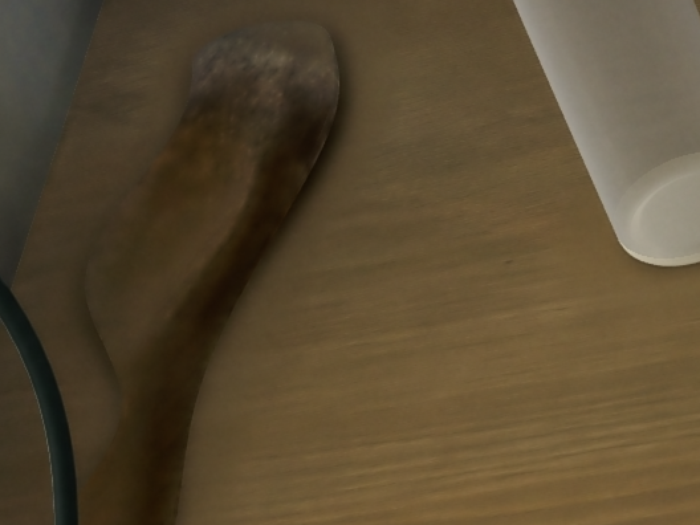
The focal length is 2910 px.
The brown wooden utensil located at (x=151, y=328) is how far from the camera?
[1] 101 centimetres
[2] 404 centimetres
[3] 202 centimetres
1
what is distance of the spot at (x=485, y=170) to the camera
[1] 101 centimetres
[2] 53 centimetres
1
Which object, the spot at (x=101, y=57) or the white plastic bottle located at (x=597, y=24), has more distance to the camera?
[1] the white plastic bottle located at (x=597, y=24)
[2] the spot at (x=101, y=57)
2
